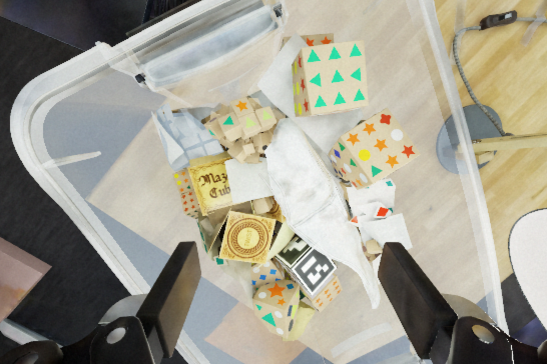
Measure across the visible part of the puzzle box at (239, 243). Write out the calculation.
Actual span ≈ 5.9 cm
Edge pixels: (236, 260), (247, 213)
Apparent span = √((247 − 236)² + (260 − 213)²) = 48 px
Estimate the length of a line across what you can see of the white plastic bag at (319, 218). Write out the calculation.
Actual span ≈ 8.6 cm
Edge pixels: (294, 232), (345, 204)
Apparent span = √((345 − 294)² + (232 − 204)²) = 58 px
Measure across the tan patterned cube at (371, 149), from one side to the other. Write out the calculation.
Actual span ≈ 5.6 cm
Edge pixels: (355, 126), (388, 174)
Apparent span = √((388 − 355)² + (174 − 126)²) = 58 px
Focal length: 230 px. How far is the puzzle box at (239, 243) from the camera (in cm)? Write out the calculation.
Depth = focal length × actual span / apparent span = 230 × 5.9 / 48 = 28.3 cm
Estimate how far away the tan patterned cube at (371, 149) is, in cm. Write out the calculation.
Depth = focal length × actual span / apparent span = 230 × 5.6 / 58 = 22.2 cm
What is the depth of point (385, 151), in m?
0.218
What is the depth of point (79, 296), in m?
1.290
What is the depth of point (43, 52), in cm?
97.4
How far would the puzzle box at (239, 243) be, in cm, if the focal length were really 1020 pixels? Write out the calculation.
Depth = focal length × actual span / apparent span = 1020 × 5.9 / 48 = 125.4 cm
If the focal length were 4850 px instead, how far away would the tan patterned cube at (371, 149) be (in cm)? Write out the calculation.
Depth = focal length × actual span / apparent span = 4850 × 5.6 / 58 = 468.3 cm
